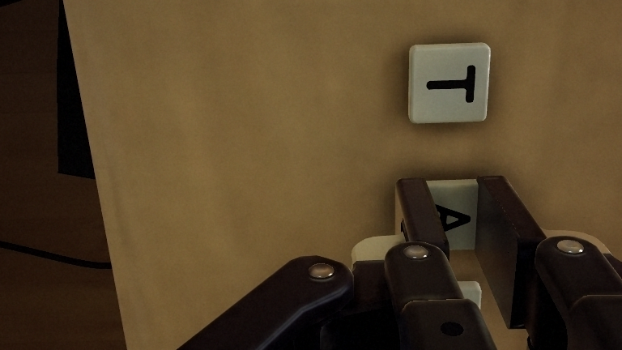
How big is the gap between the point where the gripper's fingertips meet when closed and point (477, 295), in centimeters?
2.7

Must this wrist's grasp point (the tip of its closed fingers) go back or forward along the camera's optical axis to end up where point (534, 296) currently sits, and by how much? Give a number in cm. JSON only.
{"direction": "back", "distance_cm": 4.1}

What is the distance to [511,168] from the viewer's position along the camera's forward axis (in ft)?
0.556

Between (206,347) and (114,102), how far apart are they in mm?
84

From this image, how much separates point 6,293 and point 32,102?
33.4cm

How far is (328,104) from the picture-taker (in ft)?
0.536

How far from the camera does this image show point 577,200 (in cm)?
17.3

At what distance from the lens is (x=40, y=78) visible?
0.925 meters

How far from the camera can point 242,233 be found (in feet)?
0.583

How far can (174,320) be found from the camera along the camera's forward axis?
18.9 centimetres

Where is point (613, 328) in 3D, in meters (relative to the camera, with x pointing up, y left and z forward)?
(-0.022, -0.043, 0.094)

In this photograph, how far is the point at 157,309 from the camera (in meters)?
0.188

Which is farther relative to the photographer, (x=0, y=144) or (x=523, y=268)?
(x=0, y=144)

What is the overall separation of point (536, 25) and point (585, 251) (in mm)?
60

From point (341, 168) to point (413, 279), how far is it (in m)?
0.059

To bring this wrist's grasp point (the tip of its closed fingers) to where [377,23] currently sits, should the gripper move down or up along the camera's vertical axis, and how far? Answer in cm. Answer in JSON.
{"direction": "up", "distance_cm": 4.5}

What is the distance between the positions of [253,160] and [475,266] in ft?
0.222

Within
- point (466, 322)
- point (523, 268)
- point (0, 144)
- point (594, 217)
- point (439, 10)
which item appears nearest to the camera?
point (466, 322)

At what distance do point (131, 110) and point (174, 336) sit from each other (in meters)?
0.068

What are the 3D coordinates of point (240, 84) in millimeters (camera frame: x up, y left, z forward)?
(22, 17, 162)

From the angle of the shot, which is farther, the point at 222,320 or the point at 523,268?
the point at 523,268

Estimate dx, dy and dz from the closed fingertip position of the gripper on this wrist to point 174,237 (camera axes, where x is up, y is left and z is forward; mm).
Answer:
(-8, 73, 9)

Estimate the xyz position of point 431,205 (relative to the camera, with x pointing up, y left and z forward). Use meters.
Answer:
(-0.007, -0.027, 0.149)

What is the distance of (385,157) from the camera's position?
16.9 cm

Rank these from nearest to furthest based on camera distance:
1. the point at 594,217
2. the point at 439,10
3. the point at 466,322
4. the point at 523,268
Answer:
the point at 466,322 → the point at 523,268 → the point at 439,10 → the point at 594,217

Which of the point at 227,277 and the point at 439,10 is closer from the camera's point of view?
the point at 439,10

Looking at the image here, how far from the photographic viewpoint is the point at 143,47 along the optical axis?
15.9 cm
